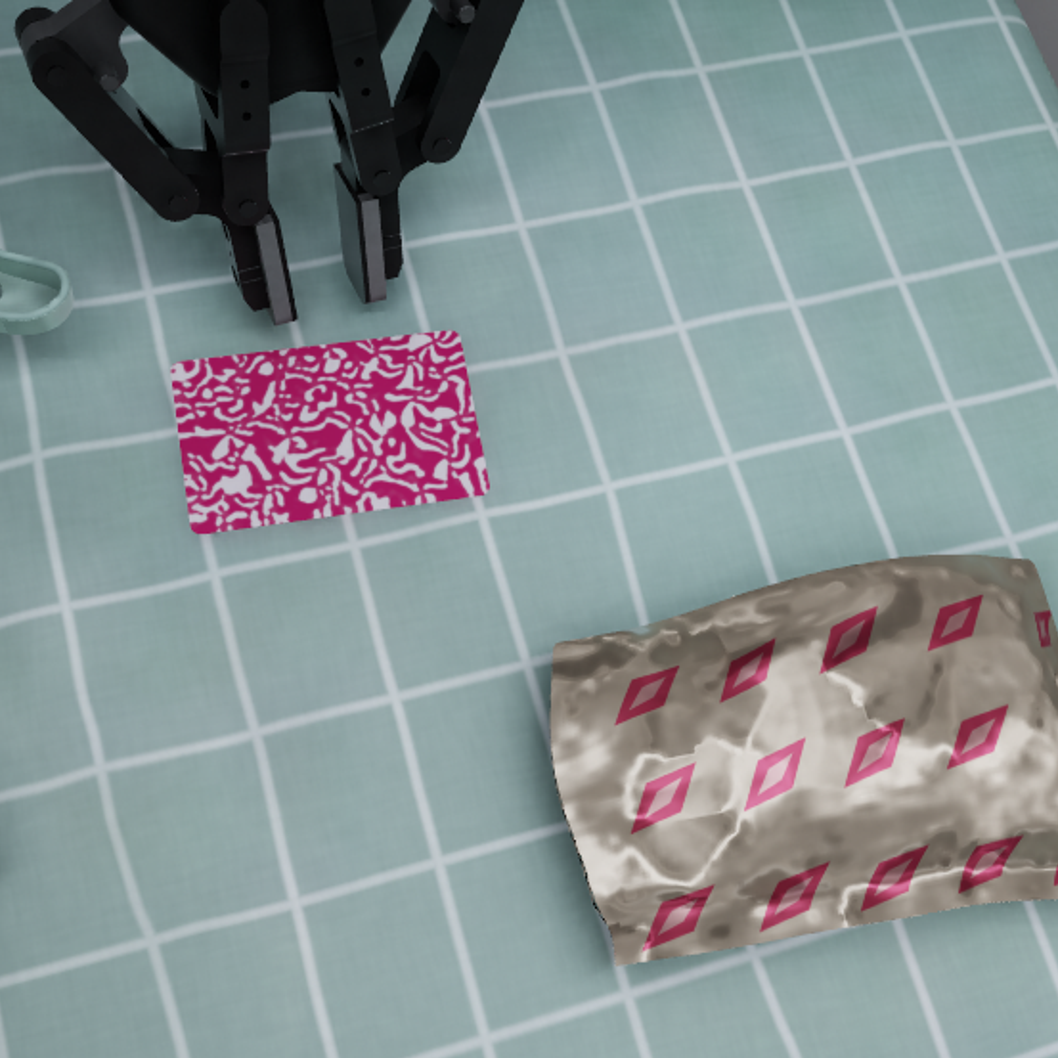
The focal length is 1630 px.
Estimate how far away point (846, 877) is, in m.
0.43
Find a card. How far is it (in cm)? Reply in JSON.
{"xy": [326, 396], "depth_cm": 48.2}
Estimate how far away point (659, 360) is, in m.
0.51
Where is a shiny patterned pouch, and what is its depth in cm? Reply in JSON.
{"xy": [768, 735], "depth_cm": 43.0}
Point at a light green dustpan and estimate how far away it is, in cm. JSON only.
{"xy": [48, 289], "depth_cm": 44.7}
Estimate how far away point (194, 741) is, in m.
0.44
